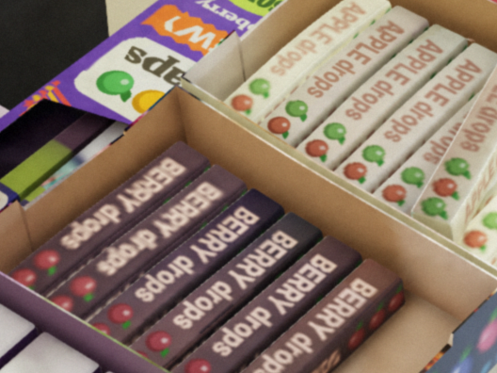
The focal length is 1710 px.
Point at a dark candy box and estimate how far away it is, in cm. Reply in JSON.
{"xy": [350, 328], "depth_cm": 57.9}
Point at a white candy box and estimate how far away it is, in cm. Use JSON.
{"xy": [463, 176], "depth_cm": 60.9}
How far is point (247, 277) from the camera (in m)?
0.59
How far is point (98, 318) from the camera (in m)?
0.58
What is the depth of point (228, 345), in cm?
57.0
